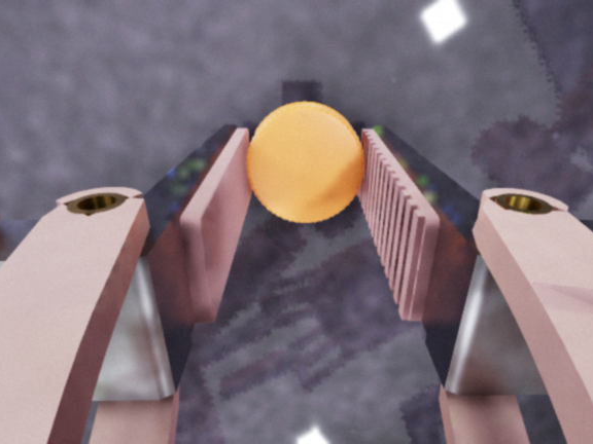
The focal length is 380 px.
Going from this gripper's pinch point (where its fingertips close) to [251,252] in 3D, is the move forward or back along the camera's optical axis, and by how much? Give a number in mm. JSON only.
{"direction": "forward", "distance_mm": 28}

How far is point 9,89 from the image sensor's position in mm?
121

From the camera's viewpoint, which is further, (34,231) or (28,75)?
(28,75)

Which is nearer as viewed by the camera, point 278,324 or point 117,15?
point 117,15

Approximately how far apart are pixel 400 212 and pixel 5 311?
0.174 ft

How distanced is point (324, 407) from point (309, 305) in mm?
47

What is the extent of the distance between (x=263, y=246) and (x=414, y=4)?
9.0 centimetres

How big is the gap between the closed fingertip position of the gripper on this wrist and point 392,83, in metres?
0.04

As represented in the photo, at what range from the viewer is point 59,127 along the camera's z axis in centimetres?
12.4

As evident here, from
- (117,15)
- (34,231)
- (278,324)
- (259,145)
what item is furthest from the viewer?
(278,324)

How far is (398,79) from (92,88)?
0.315 feet

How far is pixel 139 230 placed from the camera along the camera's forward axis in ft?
0.14

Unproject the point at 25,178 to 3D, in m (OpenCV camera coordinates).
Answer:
(-0.089, -0.014, 0.129)

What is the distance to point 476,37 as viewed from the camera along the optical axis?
115 millimetres

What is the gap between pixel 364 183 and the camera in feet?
0.33

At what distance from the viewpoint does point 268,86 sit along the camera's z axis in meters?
0.12

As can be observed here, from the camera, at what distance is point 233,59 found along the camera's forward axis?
118 millimetres

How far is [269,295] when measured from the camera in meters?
0.14

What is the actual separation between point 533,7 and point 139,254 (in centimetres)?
13.3

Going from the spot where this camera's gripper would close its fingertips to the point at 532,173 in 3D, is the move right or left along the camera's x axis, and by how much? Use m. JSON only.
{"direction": "right", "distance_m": 0.078}

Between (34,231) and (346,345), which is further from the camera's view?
(346,345)

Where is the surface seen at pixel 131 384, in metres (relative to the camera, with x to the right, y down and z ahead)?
(-0.021, 0.021, 0.050)

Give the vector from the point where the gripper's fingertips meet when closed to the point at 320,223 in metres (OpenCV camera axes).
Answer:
(0.006, 0.017, 0.025)

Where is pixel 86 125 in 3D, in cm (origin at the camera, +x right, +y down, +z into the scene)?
(-6.7, -3.1, 12.4)

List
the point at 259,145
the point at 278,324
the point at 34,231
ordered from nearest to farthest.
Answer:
the point at 34,231, the point at 259,145, the point at 278,324

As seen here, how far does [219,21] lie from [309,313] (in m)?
0.10

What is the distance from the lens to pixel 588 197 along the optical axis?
12.9 centimetres
